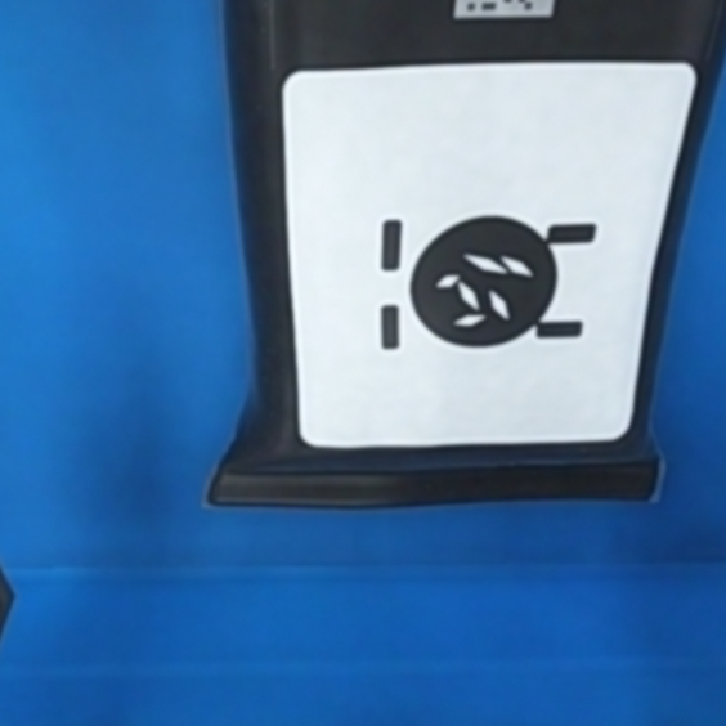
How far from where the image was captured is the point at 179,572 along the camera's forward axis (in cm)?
19.2

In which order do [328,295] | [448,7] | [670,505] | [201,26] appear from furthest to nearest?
1. [670,505]
2. [201,26]
3. [328,295]
4. [448,7]

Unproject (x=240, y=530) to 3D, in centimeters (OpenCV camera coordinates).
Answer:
(-2.7, 3.7, 19.0)

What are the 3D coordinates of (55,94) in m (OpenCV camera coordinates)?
(-0.055, -0.049, 0.154)

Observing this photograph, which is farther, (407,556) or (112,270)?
(407,556)

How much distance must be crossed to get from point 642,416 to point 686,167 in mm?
45

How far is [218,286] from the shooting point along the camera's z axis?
0.168m

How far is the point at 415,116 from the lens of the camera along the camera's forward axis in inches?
4.42

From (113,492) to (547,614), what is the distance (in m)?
0.097

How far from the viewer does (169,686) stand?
0.169m

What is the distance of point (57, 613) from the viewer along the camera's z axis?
0.183m

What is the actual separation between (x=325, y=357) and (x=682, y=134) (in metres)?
0.062

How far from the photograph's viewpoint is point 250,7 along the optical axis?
107 mm

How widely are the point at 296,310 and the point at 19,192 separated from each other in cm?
6.7

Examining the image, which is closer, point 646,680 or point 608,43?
point 608,43

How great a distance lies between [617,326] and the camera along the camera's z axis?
0.439ft

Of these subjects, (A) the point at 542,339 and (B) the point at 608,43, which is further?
(A) the point at 542,339

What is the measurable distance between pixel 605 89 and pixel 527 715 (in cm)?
11.5

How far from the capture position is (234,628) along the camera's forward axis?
0.179 metres

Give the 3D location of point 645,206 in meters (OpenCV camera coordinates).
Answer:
(0.041, -0.023, 0.122)

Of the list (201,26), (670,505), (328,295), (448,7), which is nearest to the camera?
(448,7)

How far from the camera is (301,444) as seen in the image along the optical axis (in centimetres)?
14.7

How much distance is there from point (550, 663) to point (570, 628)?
10 millimetres
